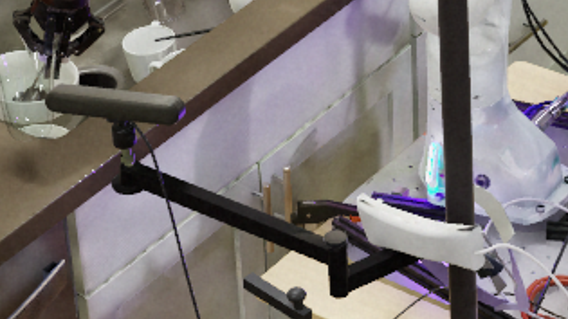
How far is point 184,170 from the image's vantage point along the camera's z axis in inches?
132.14

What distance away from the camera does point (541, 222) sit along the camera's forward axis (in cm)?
311.5

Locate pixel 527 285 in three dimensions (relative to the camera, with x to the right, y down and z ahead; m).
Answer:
(0.325, 0.168, 3.026)

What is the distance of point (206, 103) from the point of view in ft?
10.919

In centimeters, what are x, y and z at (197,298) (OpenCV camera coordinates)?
(-13.5, 21.7, 351.0)

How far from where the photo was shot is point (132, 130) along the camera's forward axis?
2.777m

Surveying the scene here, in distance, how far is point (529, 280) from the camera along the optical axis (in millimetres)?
3036

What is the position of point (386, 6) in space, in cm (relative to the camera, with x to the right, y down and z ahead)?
(16.8, -25.1, 367.7)

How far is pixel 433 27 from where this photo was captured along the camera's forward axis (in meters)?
2.929

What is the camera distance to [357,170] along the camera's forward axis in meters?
3.785

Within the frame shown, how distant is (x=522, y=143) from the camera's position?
10.157 feet

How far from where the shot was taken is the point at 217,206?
8.963ft
